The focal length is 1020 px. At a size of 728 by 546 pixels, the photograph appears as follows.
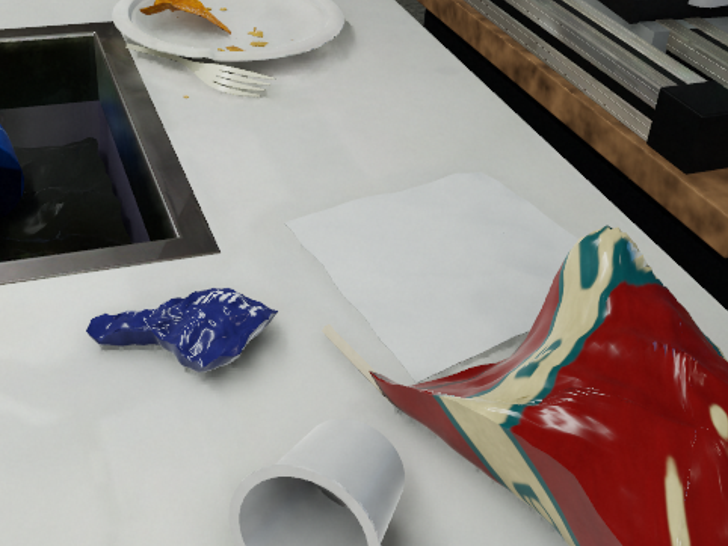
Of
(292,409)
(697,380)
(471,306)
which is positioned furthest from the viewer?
(471,306)

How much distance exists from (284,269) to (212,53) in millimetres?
213

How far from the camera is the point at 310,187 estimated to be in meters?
0.518

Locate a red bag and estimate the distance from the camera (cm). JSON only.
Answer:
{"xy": [715, 462], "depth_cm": 30.7}

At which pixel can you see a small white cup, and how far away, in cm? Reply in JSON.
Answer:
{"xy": [290, 516], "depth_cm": 32.8}

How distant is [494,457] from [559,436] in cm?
3.0

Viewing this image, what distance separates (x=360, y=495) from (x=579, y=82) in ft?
1.711

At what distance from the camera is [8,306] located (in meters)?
0.421

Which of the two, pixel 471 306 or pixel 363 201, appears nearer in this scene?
pixel 471 306

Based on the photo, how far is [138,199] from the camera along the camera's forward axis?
0.575 metres

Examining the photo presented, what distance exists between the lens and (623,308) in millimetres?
359

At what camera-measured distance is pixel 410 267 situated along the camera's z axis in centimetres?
46.0

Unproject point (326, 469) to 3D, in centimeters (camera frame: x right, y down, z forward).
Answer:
(-1.1, 5.7, 29.6)

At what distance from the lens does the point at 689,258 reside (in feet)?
2.223

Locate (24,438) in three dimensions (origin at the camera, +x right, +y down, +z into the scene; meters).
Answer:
(-0.120, 0.059, 0.360)

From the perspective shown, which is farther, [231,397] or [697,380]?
[231,397]

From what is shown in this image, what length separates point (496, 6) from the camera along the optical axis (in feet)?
2.764

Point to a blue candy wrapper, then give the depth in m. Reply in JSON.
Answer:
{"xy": [201, 341], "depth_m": 0.391}

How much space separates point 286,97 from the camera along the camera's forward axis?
0.604 metres

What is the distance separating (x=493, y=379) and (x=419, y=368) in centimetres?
3.6

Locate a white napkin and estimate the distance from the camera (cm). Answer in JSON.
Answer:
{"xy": [435, 296], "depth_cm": 44.2}
